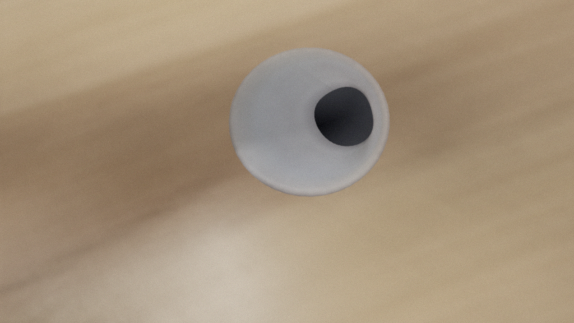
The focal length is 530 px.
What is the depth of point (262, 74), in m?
0.232
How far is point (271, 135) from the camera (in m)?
0.223
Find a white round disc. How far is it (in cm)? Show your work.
Pixel: (309, 116)
Edges: (228, 121), (389, 121)
Apparent size = 389 - 228 = 161 px
Real size: about 6.8 cm
Distance from the camera = focal length * real size / apparent size = 530 * 6.8 / 161 = 22.4 cm
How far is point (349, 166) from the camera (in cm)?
21.7
